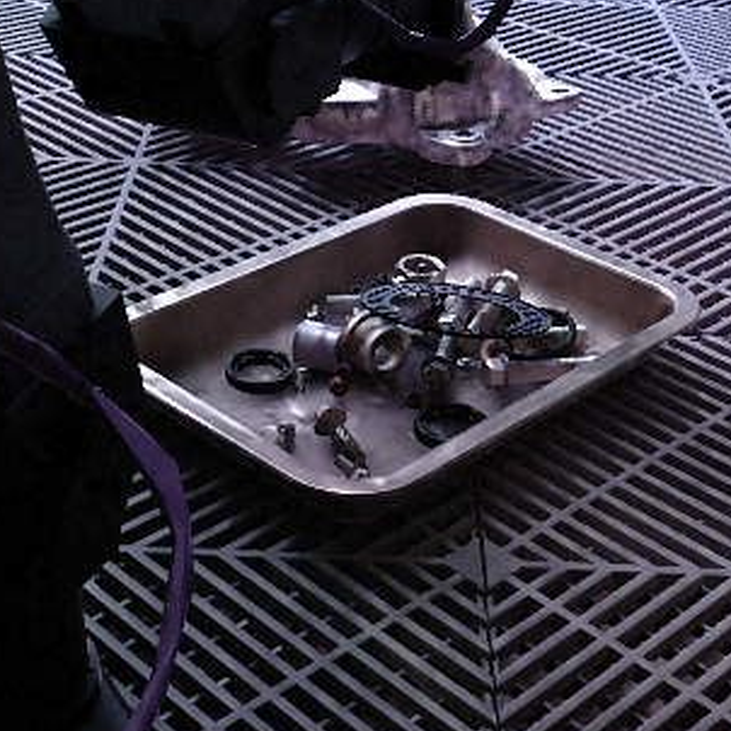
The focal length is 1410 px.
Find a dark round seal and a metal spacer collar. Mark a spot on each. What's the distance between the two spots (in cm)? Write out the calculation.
Dark round seal: at (238, 359), depth: about 68.6 cm
Metal spacer collar: at (369, 352), depth: about 66.4 cm
Offset across the image: about 6.3 cm
Depth offset = 68.6 - 66.4 = 2.2 cm
Straight-line distance = sqrt(offset across the image^2 + depth offset^2) = sqrt(6.3^2 + 2.2^2) = 6.7 cm
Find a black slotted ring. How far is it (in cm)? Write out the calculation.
Position in the image: (528, 313)
Opposite edges: (358, 298), (551, 322)
Span in pixels = sqrt((551 - 358)^2 + (322 - 298)^2) = 194 px
Physical span: about 9.5 cm
Distance = focal length * physical span / span in pixels = 1410 * 9.5 / 194 = 69.0 cm
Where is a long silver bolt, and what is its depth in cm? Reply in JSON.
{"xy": [528, 371], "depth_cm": 67.3}
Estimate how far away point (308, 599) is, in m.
0.56
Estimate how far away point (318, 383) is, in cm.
68.0
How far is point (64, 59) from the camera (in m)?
0.47
